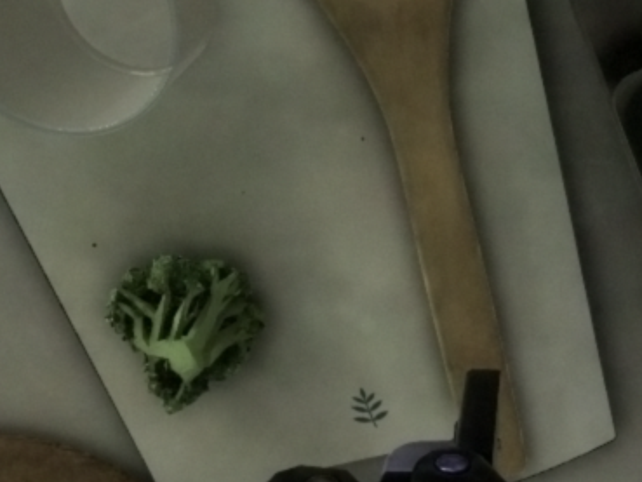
**Next, the distance between the spot at pixel (x=268, y=359) and the broccoli floret @ (x=209, y=345).
[1] 37 millimeters
[2] 23 millimeters**
1

**What's the 3D distance the spot at pixel (x=235, y=256) to the spot at pixel (x=568, y=183)?
[1] 76 millimeters
[2] 138 millimeters**
2

**What is the depth value of the broccoli floret @ (x=209, y=345)?
[1] 167 millimeters
[2] 42 millimeters
[3] 336 millimeters
[4] 83 millimeters**
3

**Estimate how far from the lens the spot at pixel (x=204, y=461) is.
[1] 390 millimeters
[2] 594 millimeters
[3] 904 millimeters**
1

